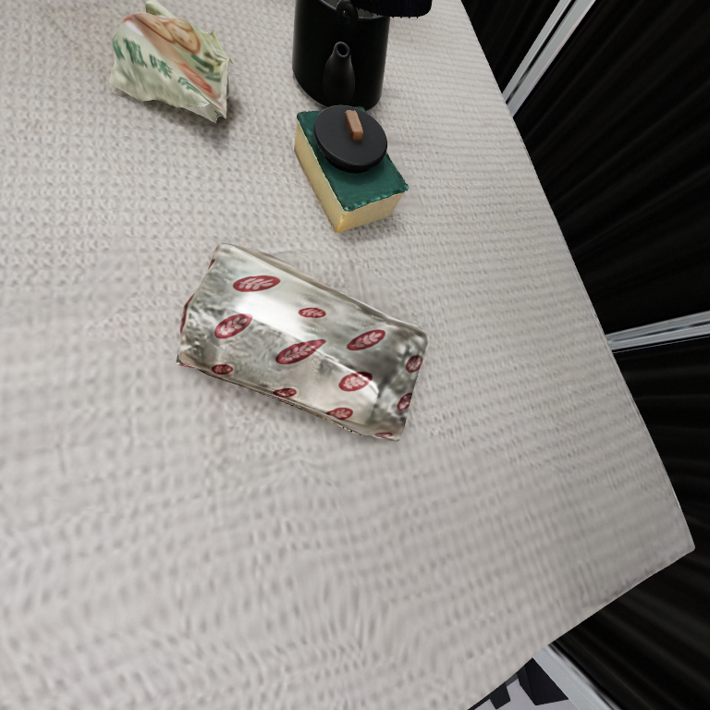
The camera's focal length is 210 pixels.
Could you check which is nearer to the camera, the kettle lid located at <354, 128> or the silver foil package located at <232, 325>? The silver foil package.
How far does the spot at <395, 622> lie from the point of view of this shot? Roughly 13.5 cm.
What depth does the camera see the spot at <619, 498> at? Roughly 18.6 cm.
Checking: how far is the silver foil package located at <232, 325> from the kettle lid located at <354, 128>? Roughly 17.4 cm.
